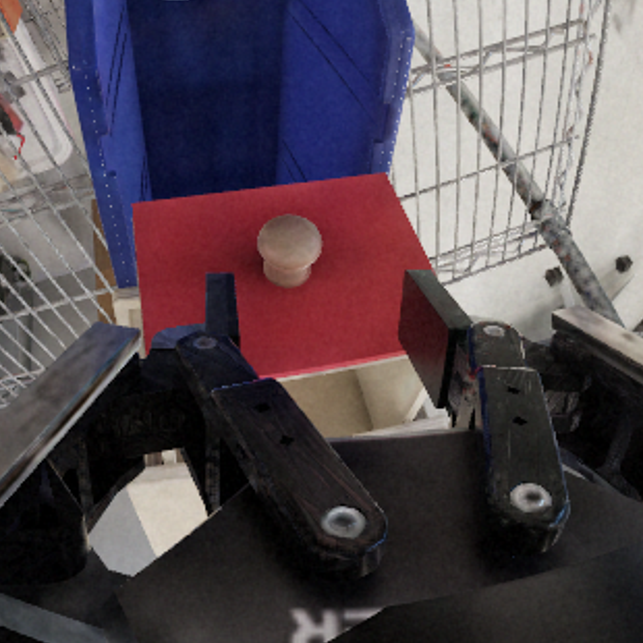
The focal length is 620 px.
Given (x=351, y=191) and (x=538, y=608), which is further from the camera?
(x=351, y=191)

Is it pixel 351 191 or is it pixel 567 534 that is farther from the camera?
pixel 351 191

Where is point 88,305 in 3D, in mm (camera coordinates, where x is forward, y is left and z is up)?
(1481, 582, 28)

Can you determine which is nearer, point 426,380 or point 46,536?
point 46,536

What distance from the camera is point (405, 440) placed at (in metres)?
0.103

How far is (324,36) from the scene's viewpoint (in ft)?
0.986

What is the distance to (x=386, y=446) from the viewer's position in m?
0.101

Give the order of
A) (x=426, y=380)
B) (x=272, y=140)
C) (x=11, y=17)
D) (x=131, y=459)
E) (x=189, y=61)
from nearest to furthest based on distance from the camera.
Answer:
(x=131, y=459) → (x=426, y=380) → (x=189, y=61) → (x=272, y=140) → (x=11, y=17)

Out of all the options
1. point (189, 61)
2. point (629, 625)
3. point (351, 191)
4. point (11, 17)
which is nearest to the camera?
point (629, 625)

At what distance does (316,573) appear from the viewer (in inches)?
2.87

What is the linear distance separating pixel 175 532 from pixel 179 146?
0.830 ft

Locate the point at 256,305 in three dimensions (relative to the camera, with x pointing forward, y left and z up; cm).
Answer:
(22.8, 2.4, 0.6)

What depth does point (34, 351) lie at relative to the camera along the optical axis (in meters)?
1.429

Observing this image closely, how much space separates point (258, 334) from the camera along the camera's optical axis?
0.222m

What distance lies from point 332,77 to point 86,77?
0.146 meters

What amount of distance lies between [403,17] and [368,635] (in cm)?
23.6

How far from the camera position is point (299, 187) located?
0.265 meters

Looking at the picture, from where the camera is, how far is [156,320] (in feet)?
0.719

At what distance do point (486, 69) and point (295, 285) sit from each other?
0.983 feet

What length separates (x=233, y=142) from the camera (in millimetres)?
415

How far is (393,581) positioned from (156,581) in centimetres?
2.9

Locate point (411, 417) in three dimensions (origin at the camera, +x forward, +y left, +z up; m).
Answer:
(0.289, -0.043, -0.046)

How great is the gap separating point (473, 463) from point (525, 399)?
0.046 ft
